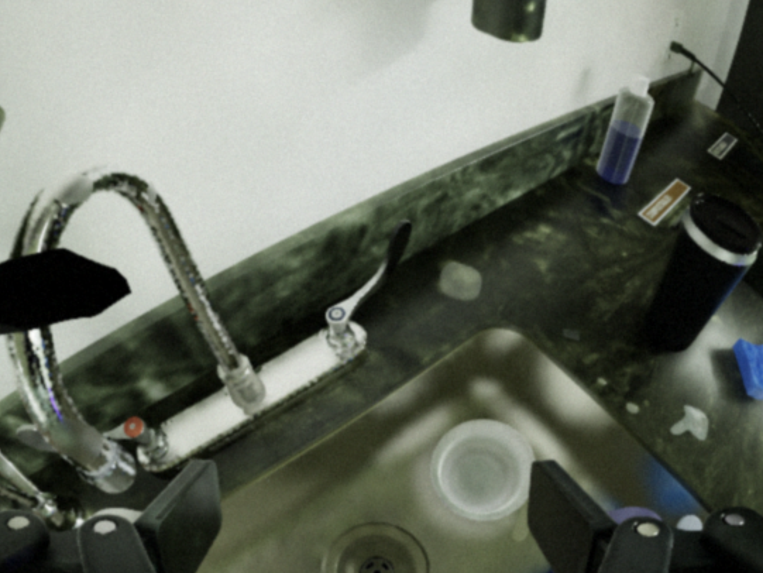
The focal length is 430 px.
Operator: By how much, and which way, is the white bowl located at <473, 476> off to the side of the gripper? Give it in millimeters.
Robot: 118 to the right
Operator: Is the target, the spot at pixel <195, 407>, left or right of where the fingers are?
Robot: left
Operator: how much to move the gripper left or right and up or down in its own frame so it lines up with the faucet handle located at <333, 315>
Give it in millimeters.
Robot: 35 to the left and 24 up
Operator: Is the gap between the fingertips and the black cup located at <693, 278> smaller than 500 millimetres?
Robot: yes
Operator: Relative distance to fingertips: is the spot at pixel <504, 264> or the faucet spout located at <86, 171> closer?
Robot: faucet spout located at <86, 171>
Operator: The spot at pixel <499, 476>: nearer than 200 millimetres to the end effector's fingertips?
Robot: no
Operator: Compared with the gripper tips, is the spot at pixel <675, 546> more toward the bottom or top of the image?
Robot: bottom
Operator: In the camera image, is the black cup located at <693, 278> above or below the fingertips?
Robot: above
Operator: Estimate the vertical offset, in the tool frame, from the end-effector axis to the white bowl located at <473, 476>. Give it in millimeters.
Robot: 176 down
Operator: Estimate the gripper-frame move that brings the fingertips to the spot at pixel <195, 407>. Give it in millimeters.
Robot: 164 to the left, 62 down and 245 forward
